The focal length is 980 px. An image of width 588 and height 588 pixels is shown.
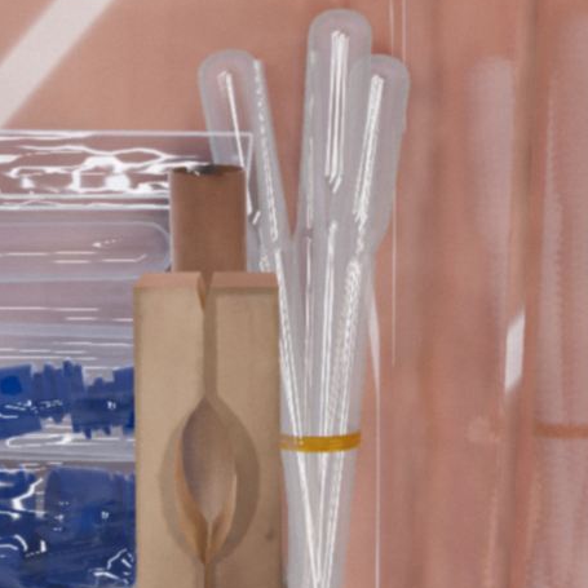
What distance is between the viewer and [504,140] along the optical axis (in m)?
0.167

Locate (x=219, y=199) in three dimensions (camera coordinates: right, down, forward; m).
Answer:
(-0.014, -0.017, 0.176)

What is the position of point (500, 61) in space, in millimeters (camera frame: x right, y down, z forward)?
(35, -40, 167)

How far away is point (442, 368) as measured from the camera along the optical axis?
7.85 inches

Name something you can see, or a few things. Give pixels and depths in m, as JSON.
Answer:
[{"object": "wooden clip", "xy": [195, 349], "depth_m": 0.110}]

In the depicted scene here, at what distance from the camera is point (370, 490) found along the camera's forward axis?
0.710 feet

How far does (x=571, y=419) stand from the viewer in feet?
0.507

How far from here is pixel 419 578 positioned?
215mm

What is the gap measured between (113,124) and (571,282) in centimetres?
9.3

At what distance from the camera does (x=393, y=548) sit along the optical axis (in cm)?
21.9

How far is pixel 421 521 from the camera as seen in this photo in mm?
213

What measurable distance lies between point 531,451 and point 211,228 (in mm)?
68

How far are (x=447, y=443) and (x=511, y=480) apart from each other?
0.024m

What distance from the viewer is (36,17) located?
0.186 m
